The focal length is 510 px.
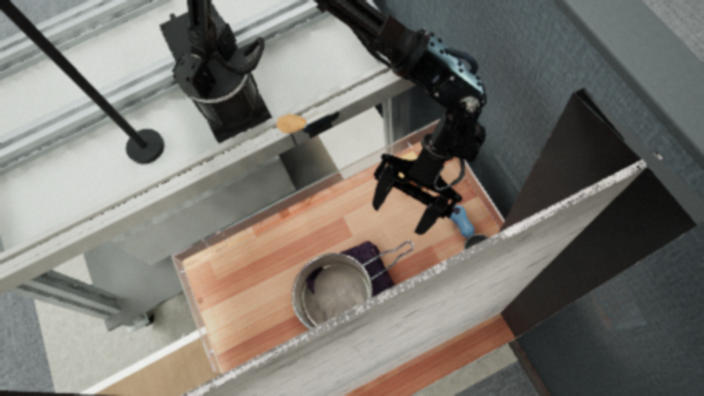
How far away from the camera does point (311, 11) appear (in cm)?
85.6

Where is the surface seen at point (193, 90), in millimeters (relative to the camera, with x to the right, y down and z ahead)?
(-202, -137, 645)

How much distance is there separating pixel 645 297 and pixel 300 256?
0.408 meters

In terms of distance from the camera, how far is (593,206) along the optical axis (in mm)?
269

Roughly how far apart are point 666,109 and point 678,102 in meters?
0.012

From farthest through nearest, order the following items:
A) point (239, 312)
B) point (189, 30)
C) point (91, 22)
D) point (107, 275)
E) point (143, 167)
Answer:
point (107, 275)
point (91, 22)
point (143, 167)
point (239, 312)
point (189, 30)

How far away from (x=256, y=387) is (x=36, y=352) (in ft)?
4.073

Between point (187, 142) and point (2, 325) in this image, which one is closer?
point (187, 142)

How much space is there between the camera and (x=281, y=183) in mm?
1067

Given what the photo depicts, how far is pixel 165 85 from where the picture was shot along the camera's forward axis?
84.8cm

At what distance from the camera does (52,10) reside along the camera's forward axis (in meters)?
1.674

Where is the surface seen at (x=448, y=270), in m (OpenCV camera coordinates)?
(0.045, 0.034, 0.236)

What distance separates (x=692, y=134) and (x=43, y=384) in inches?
54.47

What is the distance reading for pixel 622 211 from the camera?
277 millimetres

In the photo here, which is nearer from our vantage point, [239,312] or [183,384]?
[239,312]

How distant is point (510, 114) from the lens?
25.02 inches

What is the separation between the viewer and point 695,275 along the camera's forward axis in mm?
449
